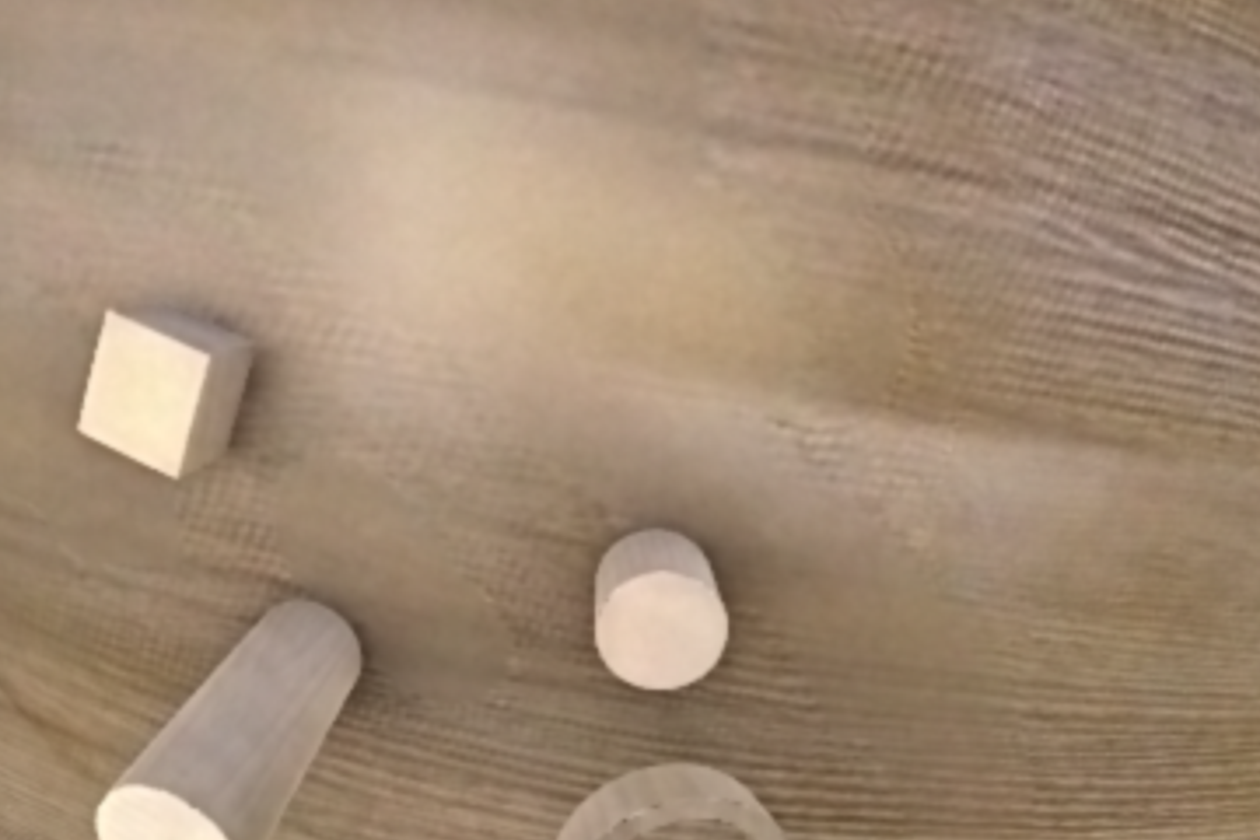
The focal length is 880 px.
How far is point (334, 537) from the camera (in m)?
0.206
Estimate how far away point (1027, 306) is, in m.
0.214
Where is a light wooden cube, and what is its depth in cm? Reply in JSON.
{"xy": [180, 418], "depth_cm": 17.3}
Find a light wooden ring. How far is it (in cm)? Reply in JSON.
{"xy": [673, 796], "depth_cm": 13.1}
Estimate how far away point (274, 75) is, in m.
0.197
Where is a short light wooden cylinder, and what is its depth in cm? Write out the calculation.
Position in the image: (680, 600)
Opposite edges: (595, 609), (723, 609)
Span in the image = 723 - 595 = 128 px
Actual span ~ 2.7 cm
Depth = focal length * actual span / span in the image = 880 * 2.7 / 128 = 18.6 cm
